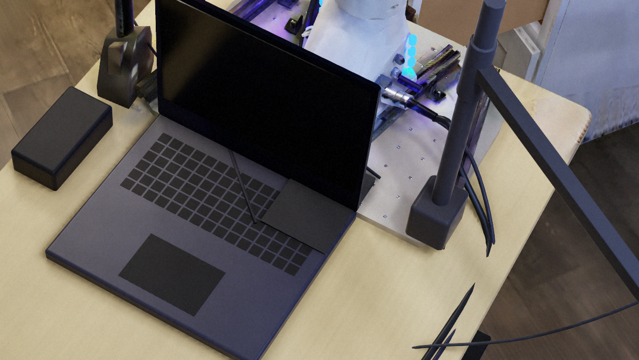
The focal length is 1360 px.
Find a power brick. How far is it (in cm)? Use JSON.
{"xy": [72, 142], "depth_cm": 191.2}
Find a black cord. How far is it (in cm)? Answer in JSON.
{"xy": [486, 204], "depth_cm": 194.3}
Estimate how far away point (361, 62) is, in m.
1.932
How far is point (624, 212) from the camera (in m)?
2.902
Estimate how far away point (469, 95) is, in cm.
163.3
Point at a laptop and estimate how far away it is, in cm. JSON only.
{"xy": [272, 119], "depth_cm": 184.8}
